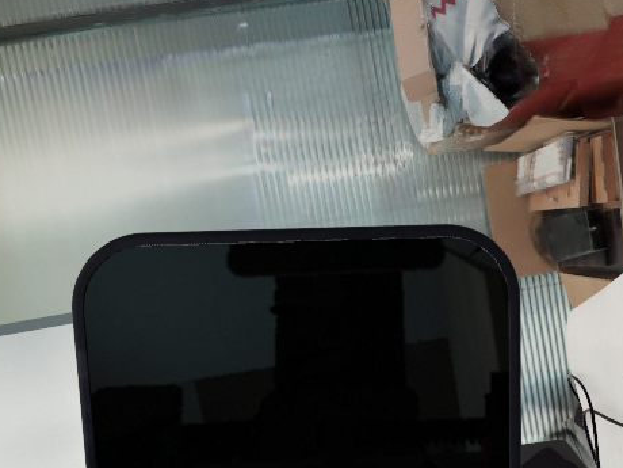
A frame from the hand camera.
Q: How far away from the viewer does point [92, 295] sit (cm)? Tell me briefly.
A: Point [92, 295] has a depth from the camera of 12.3 centimetres.
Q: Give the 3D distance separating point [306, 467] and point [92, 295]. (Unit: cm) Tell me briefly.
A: From point [306, 467] to point [92, 295] it is 4.9 centimetres.
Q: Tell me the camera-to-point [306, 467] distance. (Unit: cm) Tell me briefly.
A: The camera sees point [306, 467] at a depth of 11.9 centimetres.
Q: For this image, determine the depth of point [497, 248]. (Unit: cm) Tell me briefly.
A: Point [497, 248] sits 11.6 centimetres from the camera.
